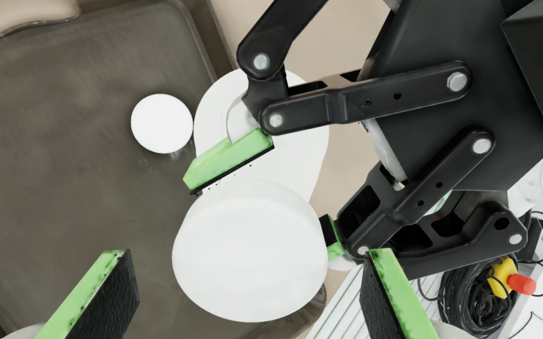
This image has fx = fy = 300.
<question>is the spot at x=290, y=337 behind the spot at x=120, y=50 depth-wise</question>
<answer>Yes.</answer>
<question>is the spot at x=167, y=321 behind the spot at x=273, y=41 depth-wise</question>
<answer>Yes.</answer>
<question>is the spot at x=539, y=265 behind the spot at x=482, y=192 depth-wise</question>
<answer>Yes.</answer>
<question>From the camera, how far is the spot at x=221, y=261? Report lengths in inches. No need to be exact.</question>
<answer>The camera is 4 inches from the spot at x=221, y=261.</answer>
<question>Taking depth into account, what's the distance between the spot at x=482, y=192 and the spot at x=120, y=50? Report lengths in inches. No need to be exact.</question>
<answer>Best guess: 11 inches.</answer>
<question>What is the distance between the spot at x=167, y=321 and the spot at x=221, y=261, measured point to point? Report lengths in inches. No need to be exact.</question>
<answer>Just about 10 inches.</answer>
